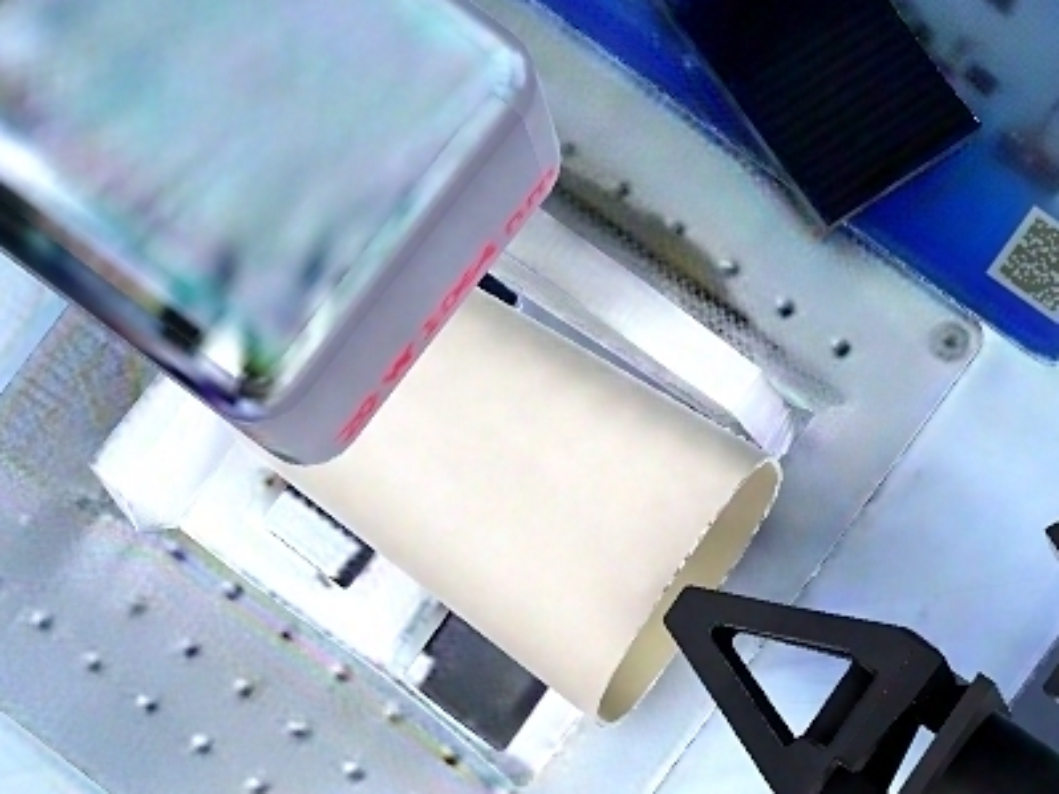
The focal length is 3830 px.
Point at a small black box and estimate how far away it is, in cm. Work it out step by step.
Location: (818, 35)
Edge pixels: (746, 121), (896, 11)
Apparent size = sqrt((896 - 746)**2 + (121 - 11)**2) = 186 px
True size ~ 6.7 cm
Distance = focal length * true size / apparent size = 3830 * 6.7 / 186 = 138.0 cm
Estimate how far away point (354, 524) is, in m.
1.278
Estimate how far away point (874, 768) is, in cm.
123.1
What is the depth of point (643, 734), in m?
1.351
